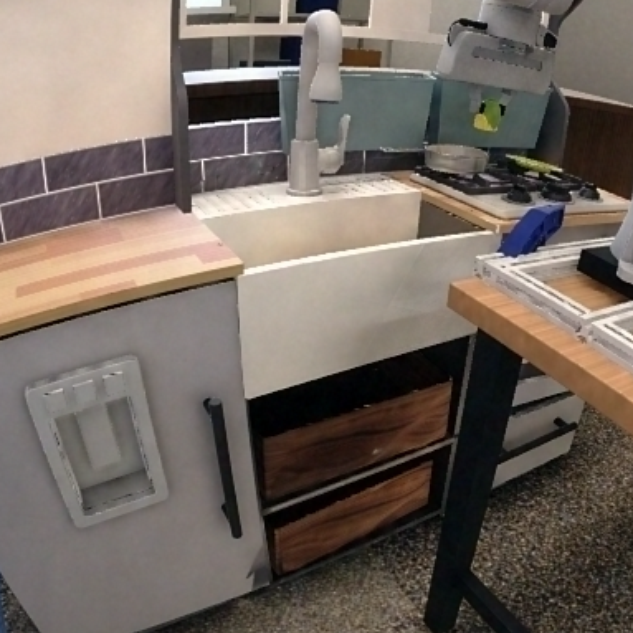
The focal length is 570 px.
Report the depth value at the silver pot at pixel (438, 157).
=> About 77.4 cm
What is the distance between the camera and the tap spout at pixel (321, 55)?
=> About 58.4 cm
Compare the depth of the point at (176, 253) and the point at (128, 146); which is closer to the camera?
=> The point at (176, 253)
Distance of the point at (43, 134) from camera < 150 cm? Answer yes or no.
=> Yes
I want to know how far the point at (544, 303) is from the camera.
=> About 44.4 cm
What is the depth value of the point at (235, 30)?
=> About 69.1 cm
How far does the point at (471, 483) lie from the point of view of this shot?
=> About 56.0 cm
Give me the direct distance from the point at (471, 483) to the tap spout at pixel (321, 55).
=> About 49.3 cm
